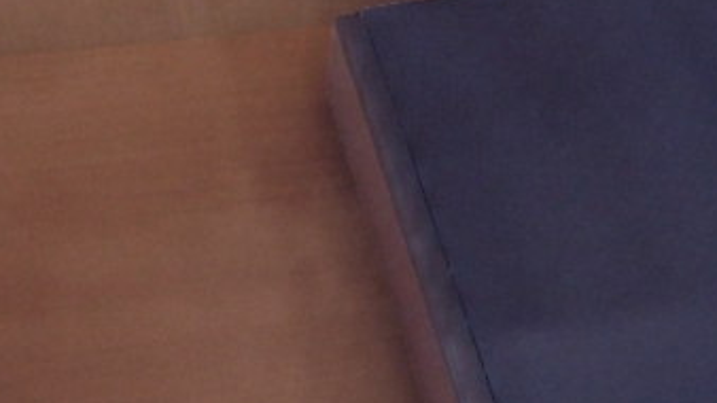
What's the range from the camera to the spot at column 312, row 281? Use a full sentence. The spot at column 312, row 281 lies at roughly 31.6 centimeters from the camera.
How far away from the viewer does the spot at column 637, row 181 sit? Use a full sentence. The camera sees the spot at column 637, row 181 at a depth of 29.1 centimeters.
Need depth of the spot at column 493, row 47 from the camera. Use a full sentence. The distance from the camera to the spot at column 493, row 47 is 30.6 centimeters.
camera to the spot at column 138, row 170 distance pls
Use a full sentence. From the viewpoint of this photo, the spot at column 138, row 170 is 32.7 centimeters away.
Of the spot at column 563, row 124 and the spot at column 268, row 43, which sits deeper in the scene? Use a full sentence. When the spot at column 563, row 124 and the spot at column 268, row 43 are compared by camera distance, the farther is the spot at column 268, row 43.
The spot at column 637, row 181 to the spot at column 312, row 281, how far? Use a full sentence. The vector from the spot at column 637, row 181 to the spot at column 312, row 281 has a length of 9.1 centimeters.
How far into the scene is the spot at column 90, row 181, counting from the camera? Use a full sentence. The spot at column 90, row 181 is at a depth of 32.4 centimeters.
